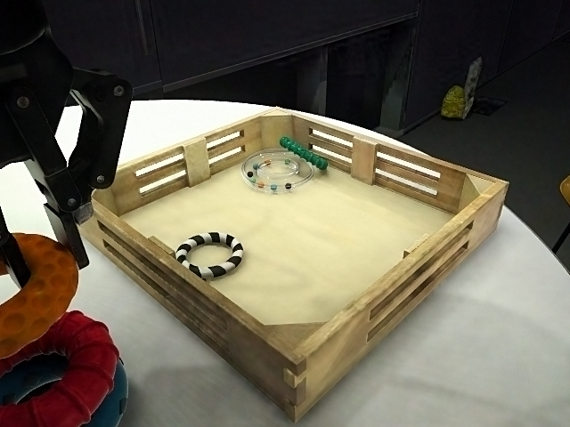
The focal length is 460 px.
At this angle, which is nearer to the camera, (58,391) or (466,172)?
(58,391)

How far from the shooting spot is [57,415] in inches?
9.30

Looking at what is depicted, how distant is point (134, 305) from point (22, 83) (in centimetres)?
21.6

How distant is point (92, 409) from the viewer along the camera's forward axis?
25.1 cm

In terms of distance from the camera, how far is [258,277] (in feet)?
1.301

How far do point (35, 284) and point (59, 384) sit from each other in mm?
60

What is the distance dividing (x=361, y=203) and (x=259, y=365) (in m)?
0.250

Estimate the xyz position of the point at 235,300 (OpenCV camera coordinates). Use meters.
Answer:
(-0.040, 0.070, 0.373)

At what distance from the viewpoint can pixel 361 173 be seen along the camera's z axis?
1.731 ft

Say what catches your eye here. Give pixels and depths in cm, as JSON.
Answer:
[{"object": "dark green ring", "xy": [315, 159], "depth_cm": 52.2}, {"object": "wooden box", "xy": [350, 265], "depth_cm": 40.7}, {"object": "clear ring", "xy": [279, 184], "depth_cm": 50.1}]

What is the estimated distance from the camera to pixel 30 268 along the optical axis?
9.56 inches

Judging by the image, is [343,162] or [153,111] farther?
[153,111]

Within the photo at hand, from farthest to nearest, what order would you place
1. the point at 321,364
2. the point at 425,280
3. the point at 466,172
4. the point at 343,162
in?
the point at 343,162, the point at 466,172, the point at 425,280, the point at 321,364

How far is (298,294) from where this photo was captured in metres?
0.378

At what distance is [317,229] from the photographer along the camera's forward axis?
45.5 centimetres

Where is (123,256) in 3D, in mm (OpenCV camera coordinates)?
(-142, 38, 406)

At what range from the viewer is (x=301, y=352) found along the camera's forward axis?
0.262m

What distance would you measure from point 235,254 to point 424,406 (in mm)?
194
